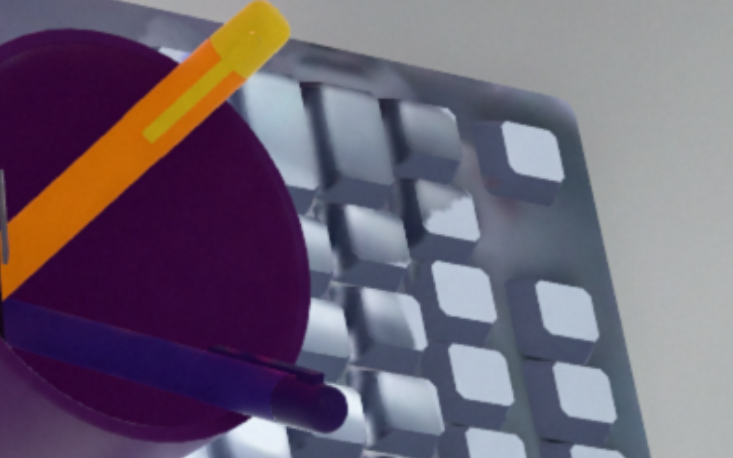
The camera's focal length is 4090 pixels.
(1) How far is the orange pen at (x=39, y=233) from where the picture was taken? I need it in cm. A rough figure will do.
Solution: 75 centimetres
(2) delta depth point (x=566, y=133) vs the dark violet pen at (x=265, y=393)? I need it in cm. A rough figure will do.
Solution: 22 centimetres
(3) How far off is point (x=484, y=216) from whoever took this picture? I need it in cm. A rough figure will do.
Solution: 91 centimetres
